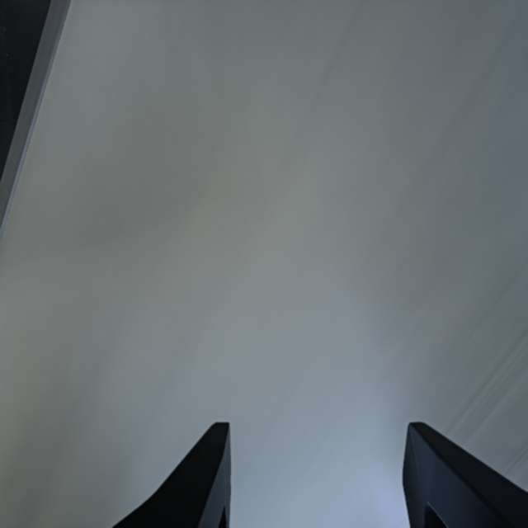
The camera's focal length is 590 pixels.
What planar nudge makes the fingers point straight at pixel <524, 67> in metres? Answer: 0.068 metres right, 0.061 metres up
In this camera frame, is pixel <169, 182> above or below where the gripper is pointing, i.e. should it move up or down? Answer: up
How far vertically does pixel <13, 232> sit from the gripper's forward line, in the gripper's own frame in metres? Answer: 0.025 metres up
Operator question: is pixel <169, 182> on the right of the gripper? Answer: no
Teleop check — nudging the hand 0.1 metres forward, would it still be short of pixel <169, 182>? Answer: no
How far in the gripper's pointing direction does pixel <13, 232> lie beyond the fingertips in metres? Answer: 0.051 metres
